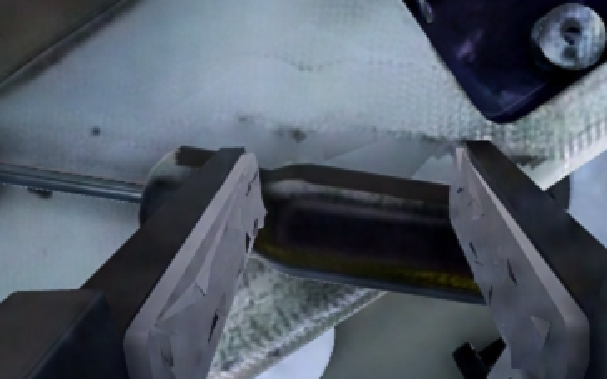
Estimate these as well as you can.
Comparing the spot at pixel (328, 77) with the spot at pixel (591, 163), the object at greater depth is the spot at pixel (591, 163).
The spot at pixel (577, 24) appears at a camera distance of 106 millimeters.
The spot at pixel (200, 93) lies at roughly 122 millimeters from the camera.
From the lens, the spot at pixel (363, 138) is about 116 millimeters away.
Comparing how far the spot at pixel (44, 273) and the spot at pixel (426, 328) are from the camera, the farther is the spot at pixel (426, 328).
